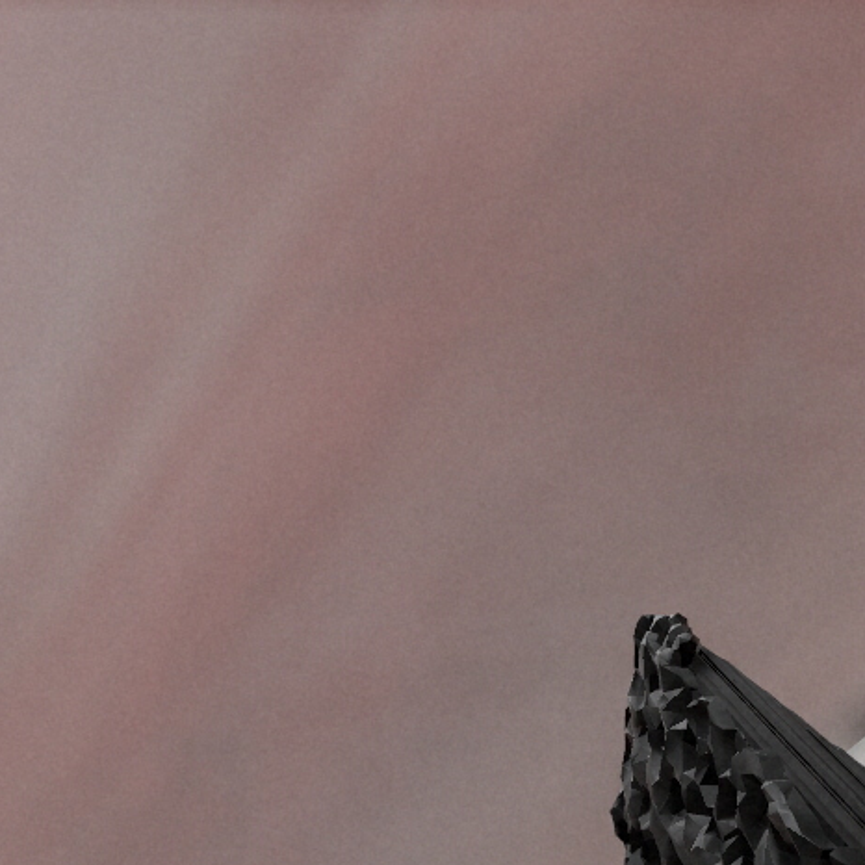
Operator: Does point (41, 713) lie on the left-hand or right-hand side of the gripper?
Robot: left
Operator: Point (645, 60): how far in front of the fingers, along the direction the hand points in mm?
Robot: 97
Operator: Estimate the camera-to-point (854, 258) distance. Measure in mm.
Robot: 166
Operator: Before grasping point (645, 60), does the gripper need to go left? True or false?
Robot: False
